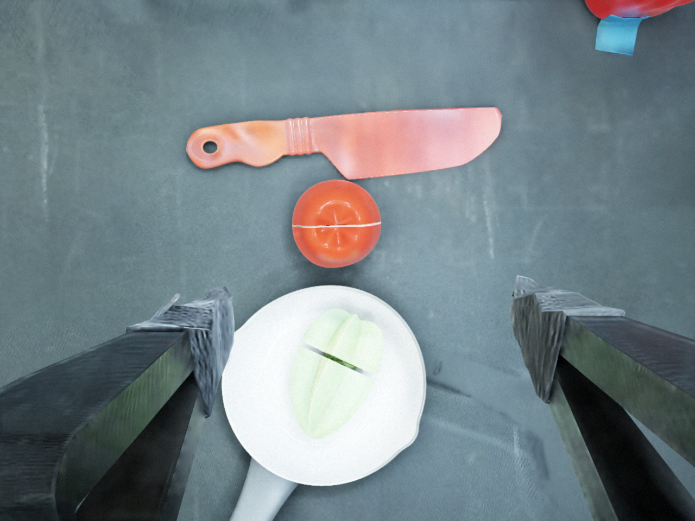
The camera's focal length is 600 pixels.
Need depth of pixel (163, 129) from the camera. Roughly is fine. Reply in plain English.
The range from the camera to pixel (163, 129) is 38 cm.
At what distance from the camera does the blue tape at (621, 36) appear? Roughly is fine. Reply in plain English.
The photo places the blue tape at (621, 36) at a depth of 38 cm.
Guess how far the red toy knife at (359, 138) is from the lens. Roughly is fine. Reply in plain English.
In camera coordinates, the red toy knife at (359, 138) has a depth of 38 cm.
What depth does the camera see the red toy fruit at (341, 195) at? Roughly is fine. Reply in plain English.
The camera's distance to the red toy fruit at (341, 195) comes out to 33 cm.
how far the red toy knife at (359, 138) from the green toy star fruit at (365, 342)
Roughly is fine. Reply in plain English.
The green toy star fruit at (365, 342) lies at a distance from the red toy knife at (359, 138) of about 13 cm.
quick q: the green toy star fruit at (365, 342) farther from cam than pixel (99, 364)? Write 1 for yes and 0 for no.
1
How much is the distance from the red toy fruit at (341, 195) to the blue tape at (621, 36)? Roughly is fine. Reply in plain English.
Measured point to point, the red toy fruit at (341, 195) and the blue tape at (621, 36) are 21 cm apart.
